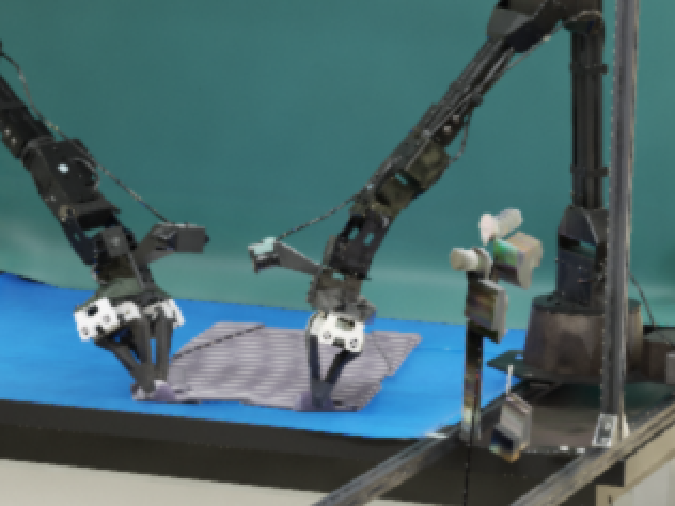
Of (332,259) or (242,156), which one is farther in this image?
(242,156)

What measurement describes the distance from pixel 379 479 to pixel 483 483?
36.8 cm

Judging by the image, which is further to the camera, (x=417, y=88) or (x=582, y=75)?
(x=417, y=88)

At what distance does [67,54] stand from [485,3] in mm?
566

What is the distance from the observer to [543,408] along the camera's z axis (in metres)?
4.378

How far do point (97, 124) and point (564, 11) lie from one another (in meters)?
0.931

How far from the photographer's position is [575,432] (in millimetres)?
4257

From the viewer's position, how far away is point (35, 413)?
4341 millimetres

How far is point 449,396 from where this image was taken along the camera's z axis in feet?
14.525

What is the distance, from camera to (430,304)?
4.895 meters

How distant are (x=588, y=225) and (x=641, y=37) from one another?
18.60 inches

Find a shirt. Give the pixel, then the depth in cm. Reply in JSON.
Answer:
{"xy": [203, 370], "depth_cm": 451.4}

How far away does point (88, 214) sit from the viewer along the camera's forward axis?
14.373ft

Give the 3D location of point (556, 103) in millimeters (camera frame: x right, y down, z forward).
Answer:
(268, -183, 4839)

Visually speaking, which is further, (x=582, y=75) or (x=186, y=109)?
(x=186, y=109)

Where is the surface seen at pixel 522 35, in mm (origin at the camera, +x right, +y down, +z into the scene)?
(201, -237, 4311)

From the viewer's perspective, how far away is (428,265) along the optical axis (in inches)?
193.63

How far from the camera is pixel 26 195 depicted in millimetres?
5095
